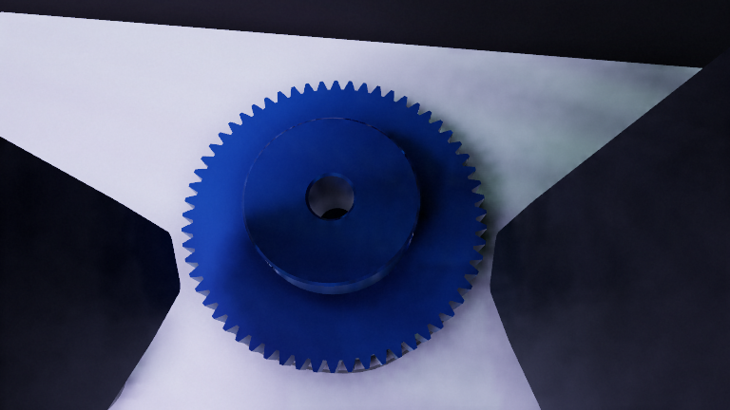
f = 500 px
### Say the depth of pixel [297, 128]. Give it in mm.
About 98 mm from the camera.

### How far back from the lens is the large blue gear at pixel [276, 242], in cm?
I'd estimate 9.1 cm.

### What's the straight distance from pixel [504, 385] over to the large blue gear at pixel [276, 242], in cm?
Straight line: 5.5 cm.

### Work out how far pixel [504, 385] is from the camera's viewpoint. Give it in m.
That's 0.102 m.

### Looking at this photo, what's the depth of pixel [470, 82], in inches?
Approximately 4.9 in.

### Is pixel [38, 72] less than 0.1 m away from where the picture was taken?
no

